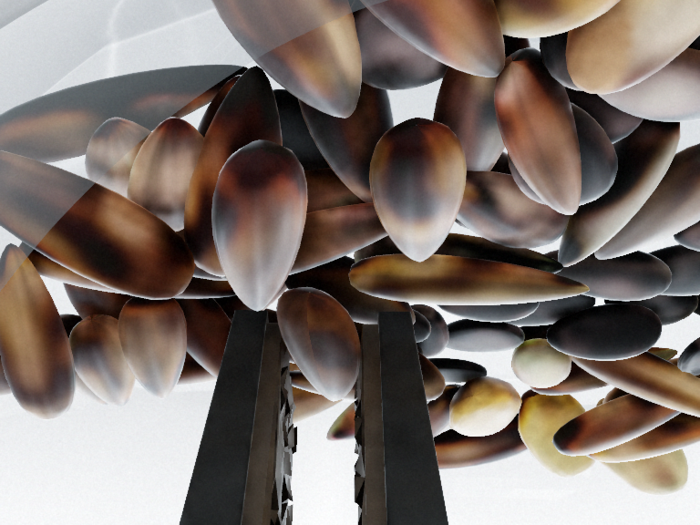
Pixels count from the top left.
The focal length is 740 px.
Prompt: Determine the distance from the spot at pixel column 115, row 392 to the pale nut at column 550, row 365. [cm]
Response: 6.3 centimeters.

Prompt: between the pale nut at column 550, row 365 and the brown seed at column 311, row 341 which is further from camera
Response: The pale nut.

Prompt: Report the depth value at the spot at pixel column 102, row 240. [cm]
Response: 6.0 centimeters.

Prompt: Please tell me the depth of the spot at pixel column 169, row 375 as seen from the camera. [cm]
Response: 10.3 centimeters.

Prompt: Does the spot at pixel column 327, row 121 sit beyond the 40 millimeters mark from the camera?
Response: Yes.

